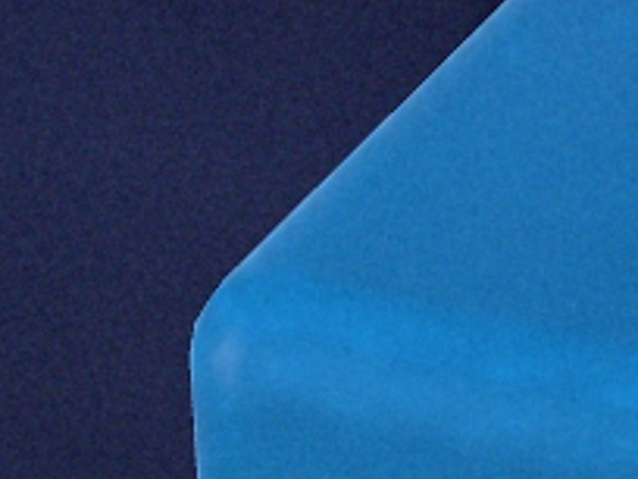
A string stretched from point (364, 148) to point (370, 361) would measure 5 cm.
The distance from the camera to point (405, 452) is 40 cm.
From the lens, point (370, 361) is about 40 cm away.
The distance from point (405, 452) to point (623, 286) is 3 cm.
